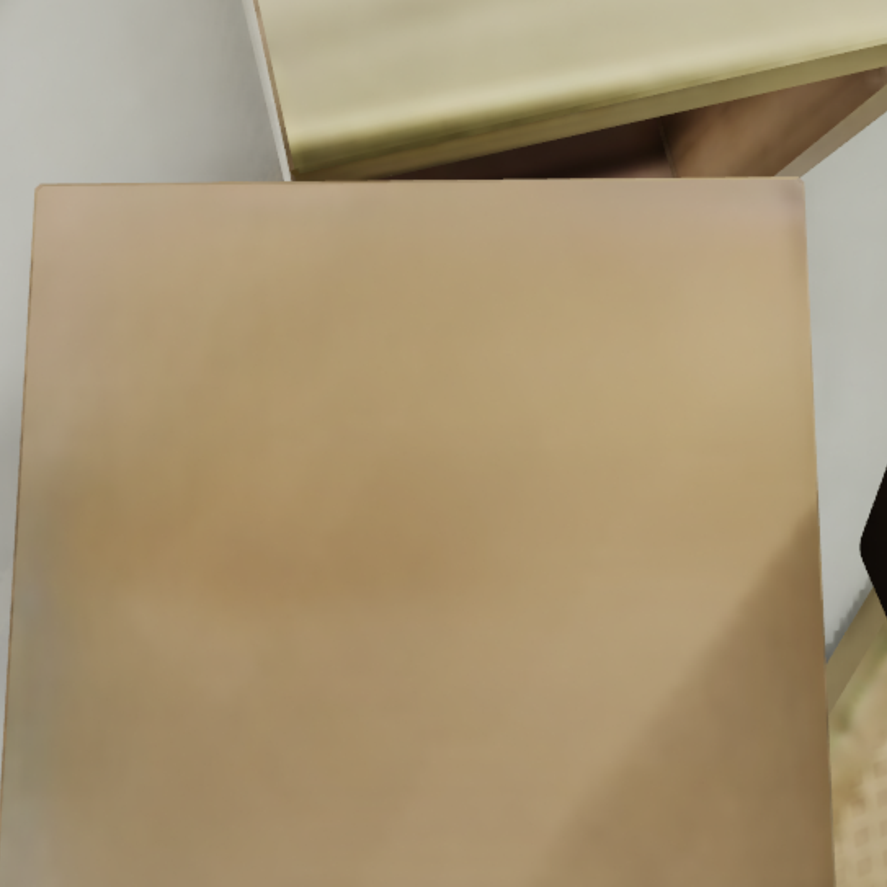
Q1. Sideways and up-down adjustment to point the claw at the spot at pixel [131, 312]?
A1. Left: 1.2 in / up: 0.6 in.

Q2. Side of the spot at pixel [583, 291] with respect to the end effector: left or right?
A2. Right.

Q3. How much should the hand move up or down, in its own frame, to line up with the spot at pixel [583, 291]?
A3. Up: 0.7 in.

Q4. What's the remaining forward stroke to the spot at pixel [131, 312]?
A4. 0.5 in.

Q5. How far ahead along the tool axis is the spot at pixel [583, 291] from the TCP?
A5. 0.5 in.

